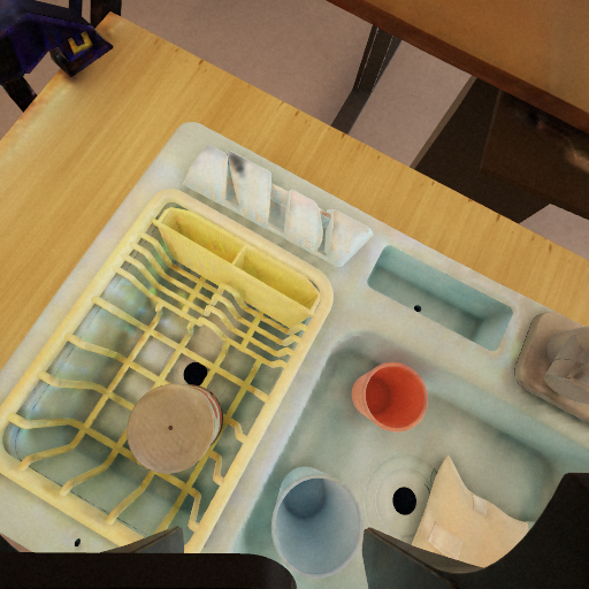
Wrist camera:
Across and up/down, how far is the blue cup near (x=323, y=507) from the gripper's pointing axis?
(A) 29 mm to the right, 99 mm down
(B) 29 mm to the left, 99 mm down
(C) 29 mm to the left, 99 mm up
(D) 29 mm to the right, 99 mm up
(A) 29 mm to the right, 99 mm down

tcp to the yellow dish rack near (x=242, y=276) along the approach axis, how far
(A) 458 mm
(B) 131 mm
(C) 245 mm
(B) 131 mm

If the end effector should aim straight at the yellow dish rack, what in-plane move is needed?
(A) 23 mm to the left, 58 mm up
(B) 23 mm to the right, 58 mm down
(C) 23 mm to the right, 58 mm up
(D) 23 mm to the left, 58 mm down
(A) 23 mm to the left, 58 mm up

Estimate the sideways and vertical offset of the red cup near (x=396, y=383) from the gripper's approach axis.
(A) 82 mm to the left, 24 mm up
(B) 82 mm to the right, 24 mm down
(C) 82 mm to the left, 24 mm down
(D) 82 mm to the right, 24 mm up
(B) 82 mm to the right, 24 mm down

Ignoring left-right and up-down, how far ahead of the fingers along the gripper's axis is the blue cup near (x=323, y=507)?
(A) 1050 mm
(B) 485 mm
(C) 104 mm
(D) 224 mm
(C) 104 mm

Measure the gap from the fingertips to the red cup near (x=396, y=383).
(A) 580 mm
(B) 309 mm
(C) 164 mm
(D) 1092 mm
(C) 164 mm

